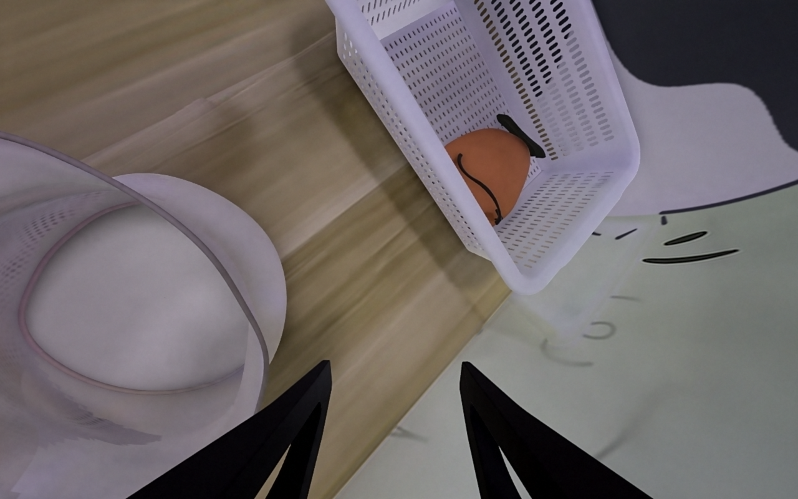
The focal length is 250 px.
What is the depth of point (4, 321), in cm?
17.5
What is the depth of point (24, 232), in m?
0.17
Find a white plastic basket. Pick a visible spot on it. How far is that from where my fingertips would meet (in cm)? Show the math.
Where the fingertips would meet: pixel (395, 373), depth ~ 10.4 cm
White plastic basket: pixel (429, 143), depth ~ 20.0 cm
Forward = object depth - fingertip depth = 20.0 - 10.4 = 9.6 cm
Right of the fingertips ~ 2.5 cm
Down from the fingertips ~ -13.6 cm
Distance = sqrt(forward**2 + right**2 + down**2) = sqrt(9.6**2 + 2.5**2 + (-13.6)**2) = 16.8 cm
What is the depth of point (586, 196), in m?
0.31
